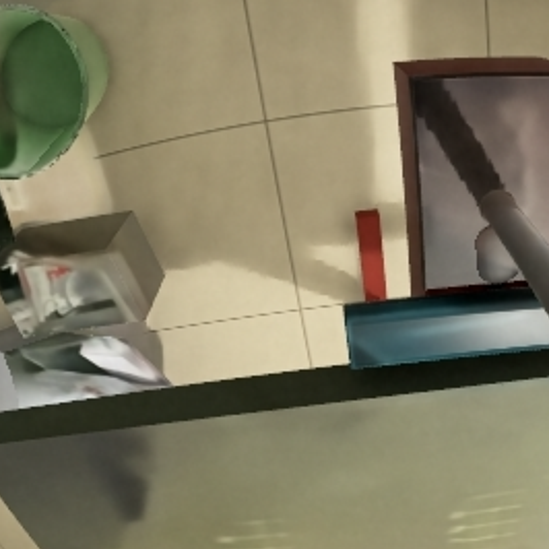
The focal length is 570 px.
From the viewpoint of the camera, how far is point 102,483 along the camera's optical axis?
0.665ft

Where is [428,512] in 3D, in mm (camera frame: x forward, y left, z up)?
(203, -60, -92)

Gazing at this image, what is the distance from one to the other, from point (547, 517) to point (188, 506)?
150 mm

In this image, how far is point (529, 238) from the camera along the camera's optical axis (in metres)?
0.129

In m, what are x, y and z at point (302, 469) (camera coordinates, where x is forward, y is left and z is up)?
(0.194, -0.009, -0.069)

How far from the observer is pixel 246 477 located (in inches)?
7.76

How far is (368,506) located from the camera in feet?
0.664

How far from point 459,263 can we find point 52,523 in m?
0.194

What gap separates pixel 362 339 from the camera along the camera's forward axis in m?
0.176

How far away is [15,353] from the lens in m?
1.058

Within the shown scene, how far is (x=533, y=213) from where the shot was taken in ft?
0.519

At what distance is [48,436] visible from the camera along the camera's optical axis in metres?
0.193

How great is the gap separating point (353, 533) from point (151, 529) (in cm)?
8.4

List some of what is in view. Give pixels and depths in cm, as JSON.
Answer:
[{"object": "green bucket", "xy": [7, 114], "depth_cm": 97.2}, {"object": "teal block", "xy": [440, 323], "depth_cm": 17.1}]
